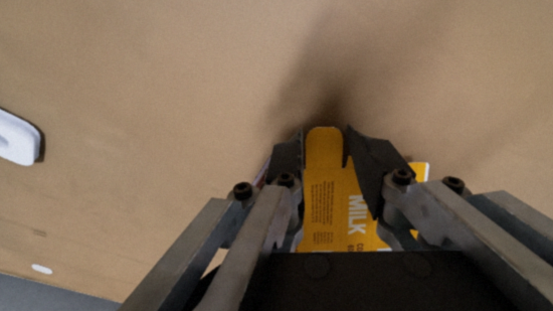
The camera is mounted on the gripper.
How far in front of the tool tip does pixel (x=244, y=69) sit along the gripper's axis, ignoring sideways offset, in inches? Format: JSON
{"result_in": 0.3}

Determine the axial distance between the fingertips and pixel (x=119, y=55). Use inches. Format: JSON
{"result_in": 0.4}

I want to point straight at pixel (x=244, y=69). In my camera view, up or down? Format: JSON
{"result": "up"}

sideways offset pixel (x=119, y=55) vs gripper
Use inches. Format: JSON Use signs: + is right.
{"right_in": -4.7}

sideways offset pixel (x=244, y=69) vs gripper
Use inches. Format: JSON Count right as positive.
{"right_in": -1.8}

